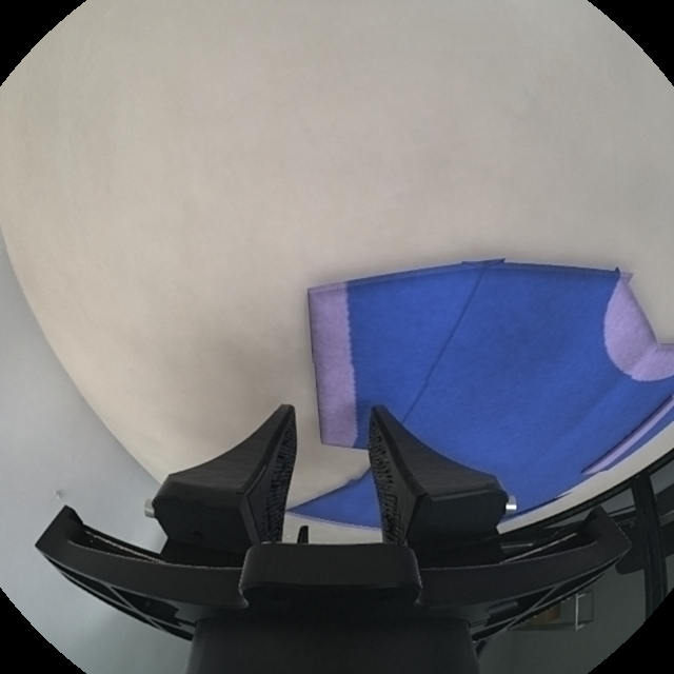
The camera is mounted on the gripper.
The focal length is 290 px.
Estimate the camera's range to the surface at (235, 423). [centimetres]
The surface at (235, 423) sits about 19.0 centimetres away.
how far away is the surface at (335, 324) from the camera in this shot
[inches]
Roughly 4.2 inches.
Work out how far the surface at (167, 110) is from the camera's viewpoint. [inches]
2.4 inches or so.
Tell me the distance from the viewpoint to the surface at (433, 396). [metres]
Its depth is about 0.126 metres.
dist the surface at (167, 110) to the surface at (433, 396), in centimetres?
Approximately 15.5 centimetres.
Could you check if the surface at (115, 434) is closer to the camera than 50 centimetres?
yes
